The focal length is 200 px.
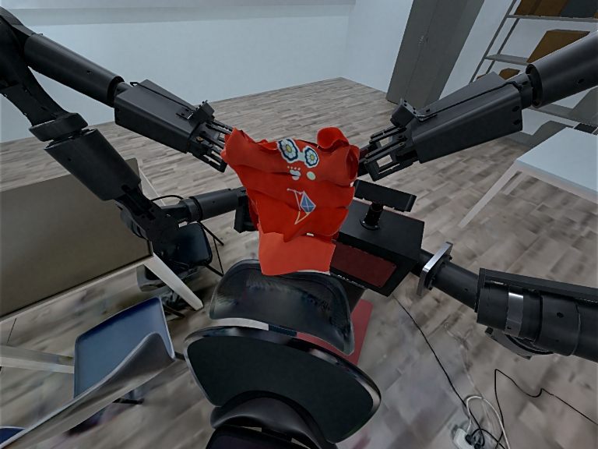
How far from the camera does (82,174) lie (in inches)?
12.07

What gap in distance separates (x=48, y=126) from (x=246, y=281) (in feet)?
1.328

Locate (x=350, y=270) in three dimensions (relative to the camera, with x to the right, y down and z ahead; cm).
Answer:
(19.3, 17.3, 74.4)

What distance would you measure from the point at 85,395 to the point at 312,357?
25.75 inches

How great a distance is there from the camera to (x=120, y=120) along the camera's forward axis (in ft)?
0.929

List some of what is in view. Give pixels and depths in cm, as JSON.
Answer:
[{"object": "black office chair", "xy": [279, 381], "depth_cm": 61.9}, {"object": "red printed shirt", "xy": [292, 176], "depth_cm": 31.0}]

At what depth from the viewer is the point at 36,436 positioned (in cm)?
56.6

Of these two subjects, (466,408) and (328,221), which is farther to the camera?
(466,408)

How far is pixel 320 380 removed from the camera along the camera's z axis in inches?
21.79

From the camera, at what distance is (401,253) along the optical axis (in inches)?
22.54

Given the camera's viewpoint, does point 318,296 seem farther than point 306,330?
No

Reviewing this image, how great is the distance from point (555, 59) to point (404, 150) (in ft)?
0.465

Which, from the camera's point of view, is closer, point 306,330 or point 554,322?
point 554,322

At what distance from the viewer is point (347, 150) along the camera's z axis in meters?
0.257

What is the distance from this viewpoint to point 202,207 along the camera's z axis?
535 mm

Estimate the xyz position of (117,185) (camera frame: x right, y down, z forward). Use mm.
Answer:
(-304, -66, 334)

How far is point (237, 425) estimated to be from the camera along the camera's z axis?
2.735 feet

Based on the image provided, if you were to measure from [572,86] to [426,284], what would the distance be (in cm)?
54.1
